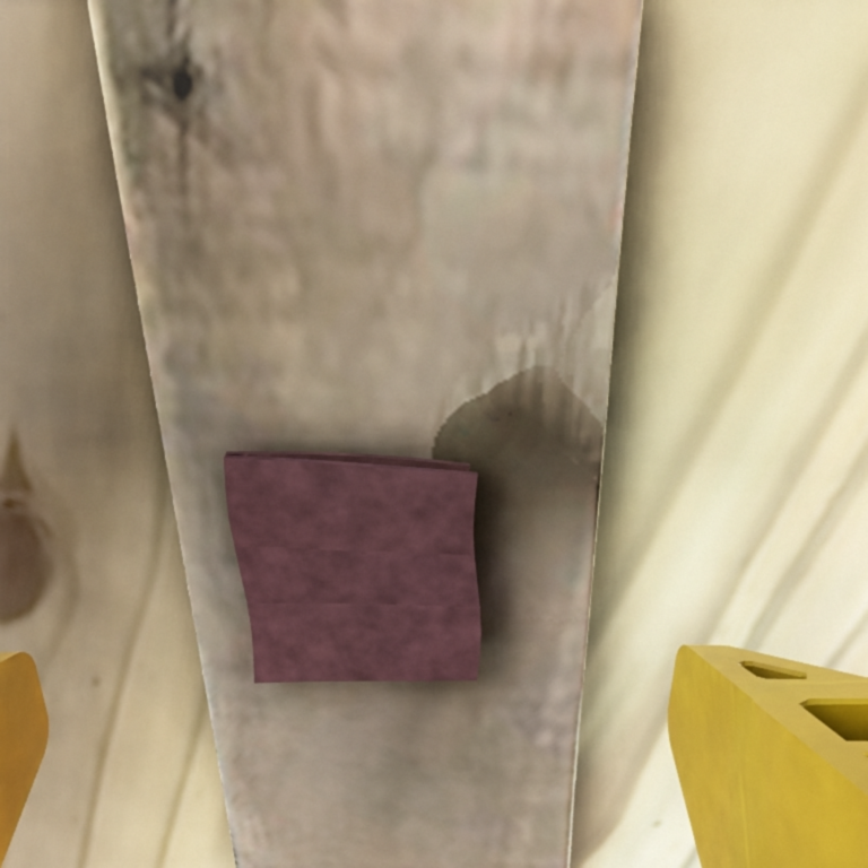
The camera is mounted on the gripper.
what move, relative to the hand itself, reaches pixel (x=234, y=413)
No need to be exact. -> left by 2 cm, then up by 2 cm, then forward by 4 cm
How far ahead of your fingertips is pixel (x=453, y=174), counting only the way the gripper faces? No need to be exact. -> 3 cm
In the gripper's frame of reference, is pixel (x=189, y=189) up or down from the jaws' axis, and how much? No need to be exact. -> up by 6 cm
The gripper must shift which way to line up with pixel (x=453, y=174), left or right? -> right
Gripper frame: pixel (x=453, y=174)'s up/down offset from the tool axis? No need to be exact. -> up by 6 cm
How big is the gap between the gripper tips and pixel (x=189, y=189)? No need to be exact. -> 7 cm
